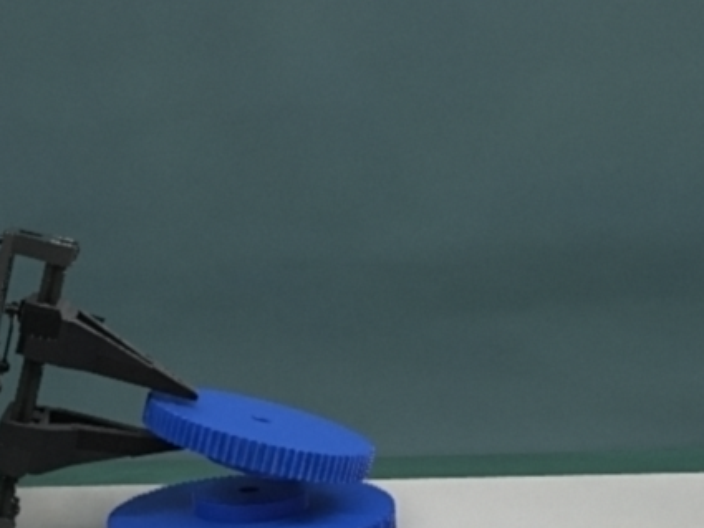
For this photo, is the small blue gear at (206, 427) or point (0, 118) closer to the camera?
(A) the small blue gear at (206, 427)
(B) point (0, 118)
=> A
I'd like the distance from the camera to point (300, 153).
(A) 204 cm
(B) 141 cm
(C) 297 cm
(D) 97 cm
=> D
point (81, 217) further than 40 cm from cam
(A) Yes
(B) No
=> A
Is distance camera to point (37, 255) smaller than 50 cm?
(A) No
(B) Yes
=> A
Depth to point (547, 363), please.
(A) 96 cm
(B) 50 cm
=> A
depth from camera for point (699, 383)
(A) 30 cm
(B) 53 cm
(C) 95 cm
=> C
